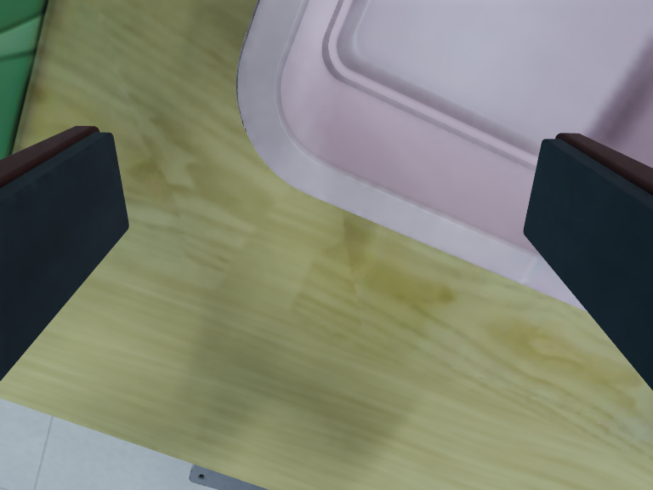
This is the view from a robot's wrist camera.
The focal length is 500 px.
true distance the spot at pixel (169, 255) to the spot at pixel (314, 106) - 178 millimetres.
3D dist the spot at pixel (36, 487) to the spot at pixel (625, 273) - 1821 millimetres.
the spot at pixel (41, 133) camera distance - 278 millimetres.
